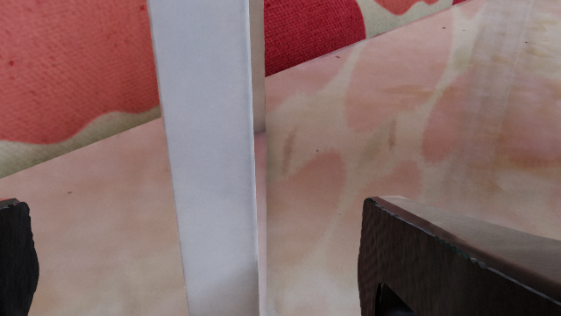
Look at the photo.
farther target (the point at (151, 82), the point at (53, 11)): the point at (151, 82)
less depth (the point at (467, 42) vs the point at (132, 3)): the point at (132, 3)
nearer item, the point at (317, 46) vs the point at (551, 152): the point at (551, 152)
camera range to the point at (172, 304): 0.196 m
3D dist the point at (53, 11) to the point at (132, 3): 0.046 m
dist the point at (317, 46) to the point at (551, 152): 0.206 m
